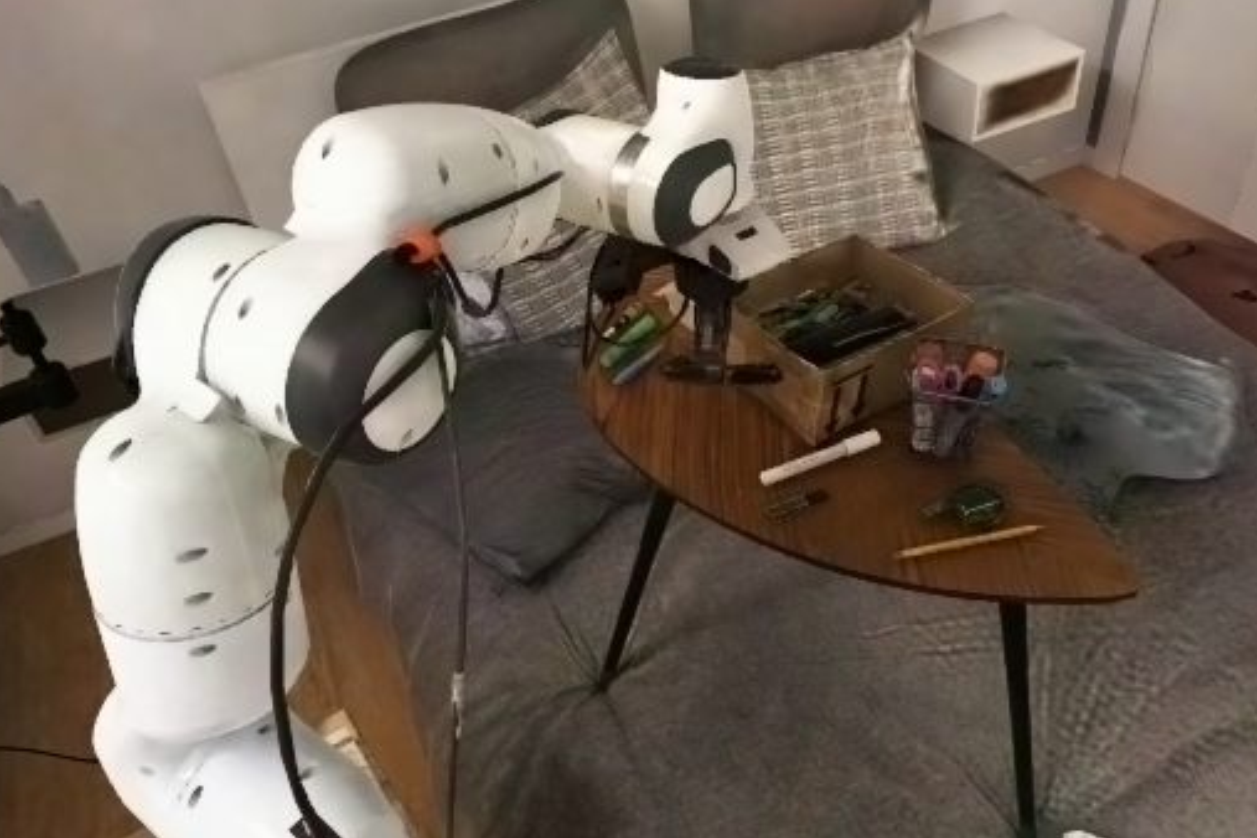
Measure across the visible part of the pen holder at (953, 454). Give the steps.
True size ≈ 8.6 cm
Edge pixels: (907, 390), (991, 407)
Apparent size = √((991 − 907)² + (407 − 390)²) = 86 px
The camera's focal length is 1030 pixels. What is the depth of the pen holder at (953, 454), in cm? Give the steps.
Depth = focal length × true size / apparent size = 1030 × 8.6 / 86 = 103.0 cm
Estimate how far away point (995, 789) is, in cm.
134.2
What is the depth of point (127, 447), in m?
0.535
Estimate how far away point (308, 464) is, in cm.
257.4
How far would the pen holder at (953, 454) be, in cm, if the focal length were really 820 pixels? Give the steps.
Depth = focal length × true size / apparent size = 820 × 8.6 / 86 = 82.0 cm
